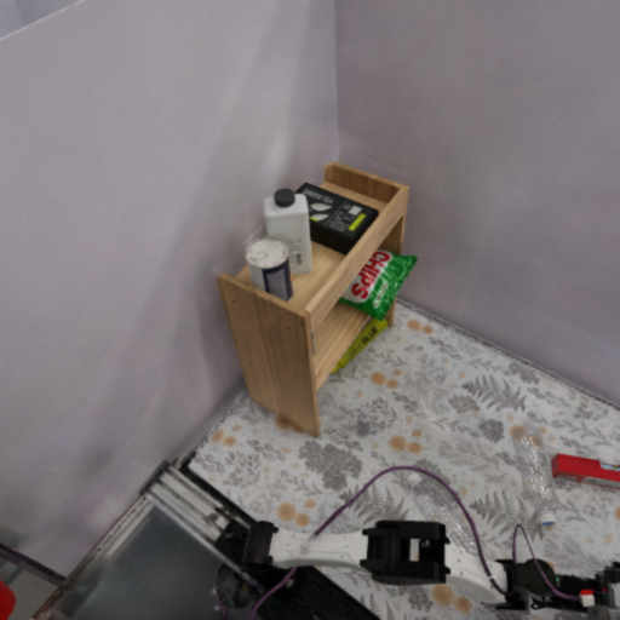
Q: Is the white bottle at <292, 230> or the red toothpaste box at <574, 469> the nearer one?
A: The white bottle.
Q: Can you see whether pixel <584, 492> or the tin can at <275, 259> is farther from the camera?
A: Pixel <584, 492>.
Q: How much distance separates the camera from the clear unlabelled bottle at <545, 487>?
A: Around 1.118 m.
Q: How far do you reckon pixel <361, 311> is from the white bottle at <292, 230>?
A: Around 0.367 m.
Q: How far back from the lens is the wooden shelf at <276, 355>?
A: Around 1.074 m.
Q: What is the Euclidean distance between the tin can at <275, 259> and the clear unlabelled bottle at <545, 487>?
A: Around 0.749 m.
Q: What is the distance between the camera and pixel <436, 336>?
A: Around 1.449 m.
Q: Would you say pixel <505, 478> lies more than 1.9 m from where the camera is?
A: No.
